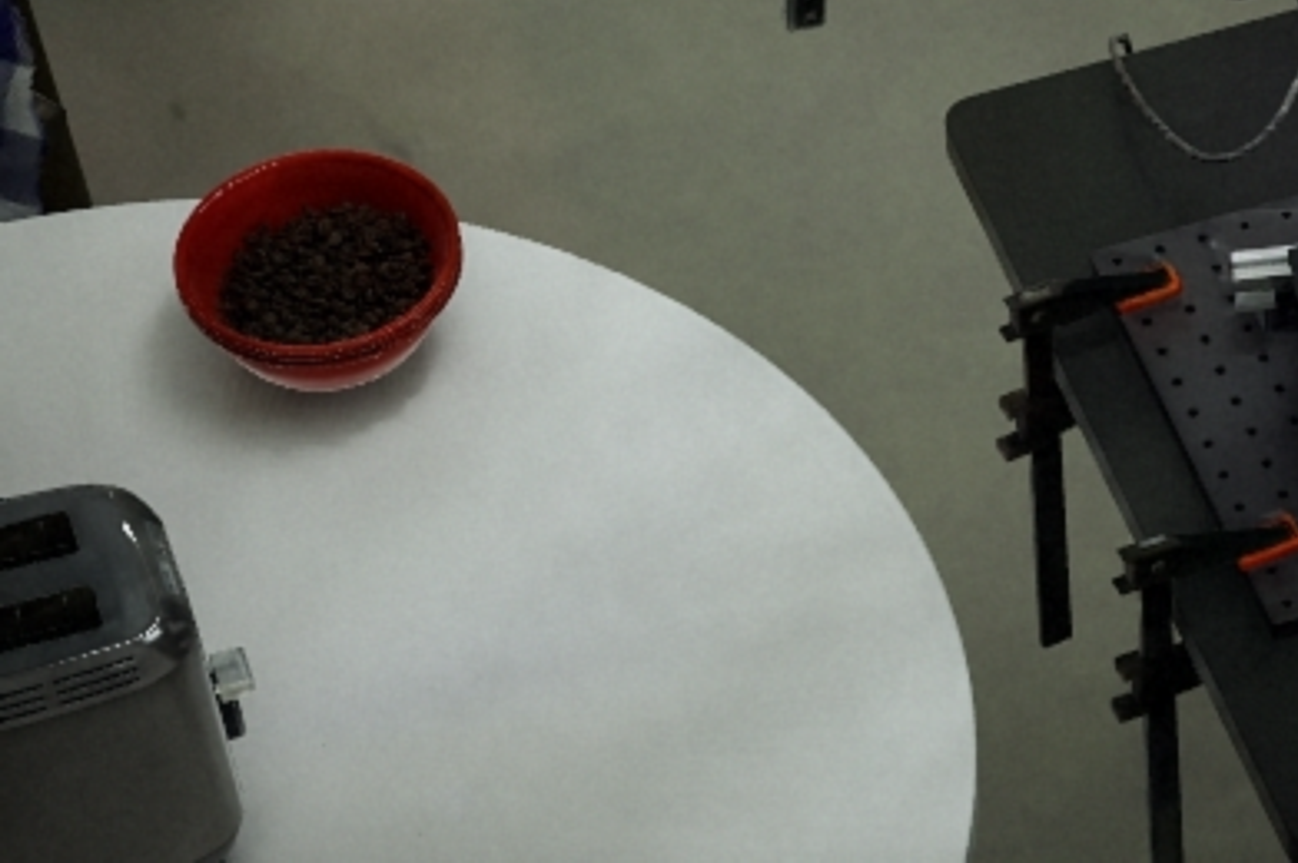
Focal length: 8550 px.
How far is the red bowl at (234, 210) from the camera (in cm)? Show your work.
Physical span ≈ 16.5 cm
Edge pixels: (172, 252), (457, 252)
Apparent span = 457 − 172 = 285 px
Depth = focal length × physical span ÷ apparent span = 8550 × 16.5 ÷ 285 = 495.0 cm
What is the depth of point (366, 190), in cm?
497.7
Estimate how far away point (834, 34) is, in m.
6.20
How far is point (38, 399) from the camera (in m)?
4.94
